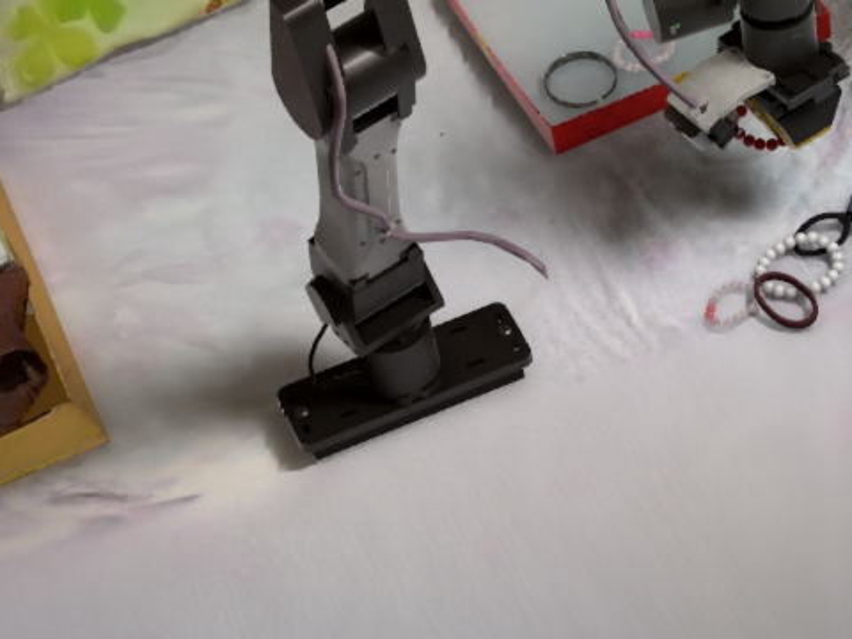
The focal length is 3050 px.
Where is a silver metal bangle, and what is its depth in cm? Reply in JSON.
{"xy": [588, 57], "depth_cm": 266.5}
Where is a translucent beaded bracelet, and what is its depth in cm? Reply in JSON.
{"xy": [746, 284], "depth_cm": 245.2}
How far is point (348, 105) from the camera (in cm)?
212.6
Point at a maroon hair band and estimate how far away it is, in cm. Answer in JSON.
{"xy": [785, 323], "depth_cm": 241.5}
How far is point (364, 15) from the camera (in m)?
2.144
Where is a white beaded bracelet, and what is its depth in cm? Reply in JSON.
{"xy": [813, 236], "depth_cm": 245.6}
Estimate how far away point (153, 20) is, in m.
2.776
